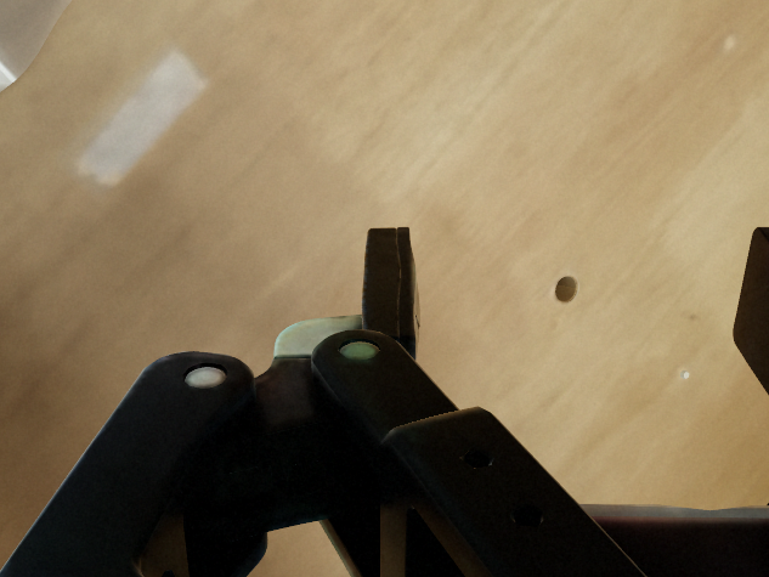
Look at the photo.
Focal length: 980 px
The estimated depth of the surface at (x=719, y=60) from the camera is 34.0 cm.
Relative to the end effector, the surface at (x=719, y=60) falls on the right.
From the end effector fingertips to the surface at (x=419, y=156) it is 14.1 cm.
